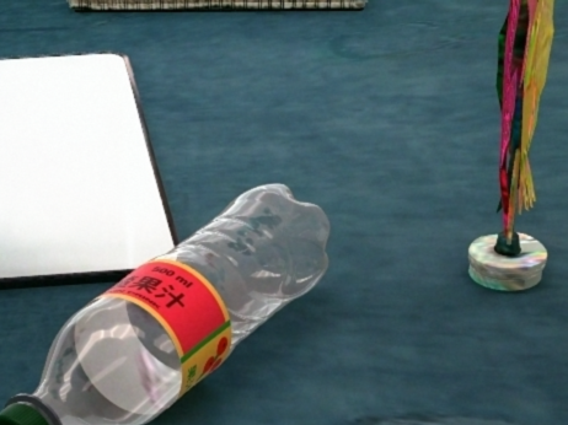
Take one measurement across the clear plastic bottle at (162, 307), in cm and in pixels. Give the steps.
Actual size ≈ 6.1 cm
Edge pixels: (134, 271), (212, 372)
Apparent size = √((212 - 134)² + (372 - 271)²) = 128 px
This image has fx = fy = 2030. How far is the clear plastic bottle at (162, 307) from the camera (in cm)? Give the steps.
Distance from the camera = focal length · actual size / apparent size = 2030 · 6.1 / 128 = 96.7 cm
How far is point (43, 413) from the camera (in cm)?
89.7
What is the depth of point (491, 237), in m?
1.098
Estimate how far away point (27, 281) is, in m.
1.079
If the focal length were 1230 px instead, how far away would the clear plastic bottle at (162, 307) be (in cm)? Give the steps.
Distance from the camera = focal length · actual size / apparent size = 1230 · 6.1 / 128 = 58.6 cm
